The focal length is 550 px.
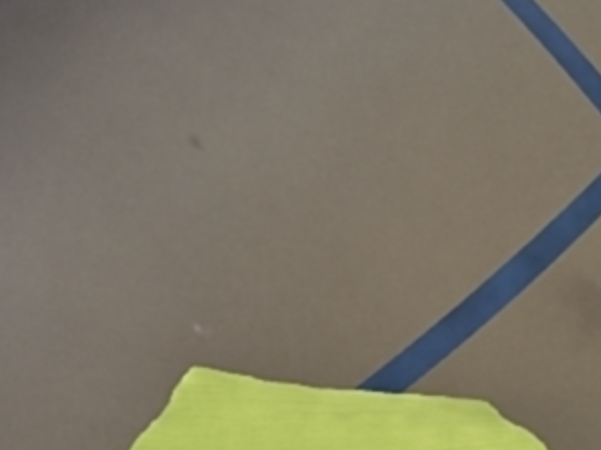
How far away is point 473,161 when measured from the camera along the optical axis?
0.496 feet

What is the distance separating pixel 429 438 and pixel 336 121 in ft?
0.341

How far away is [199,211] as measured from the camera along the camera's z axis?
156mm

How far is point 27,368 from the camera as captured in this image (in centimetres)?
15.6

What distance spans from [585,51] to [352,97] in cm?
7.7

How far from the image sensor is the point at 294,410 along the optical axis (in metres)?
0.083

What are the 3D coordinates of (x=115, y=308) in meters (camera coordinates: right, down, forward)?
(-0.055, 0.025, 0.156)

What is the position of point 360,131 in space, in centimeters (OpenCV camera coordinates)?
(1.7, -2.7, 15.5)

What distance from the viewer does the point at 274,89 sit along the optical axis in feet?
0.519

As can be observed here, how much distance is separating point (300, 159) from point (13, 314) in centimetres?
10.4

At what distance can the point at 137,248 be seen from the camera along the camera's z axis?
0.157 metres

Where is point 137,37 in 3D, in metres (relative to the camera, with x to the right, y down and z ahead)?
(-0.053, -0.059, 0.164)

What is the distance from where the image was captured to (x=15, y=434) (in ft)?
0.507

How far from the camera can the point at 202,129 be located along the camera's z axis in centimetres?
15.9

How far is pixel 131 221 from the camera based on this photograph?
0.158 metres

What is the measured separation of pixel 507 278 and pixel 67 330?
131 mm
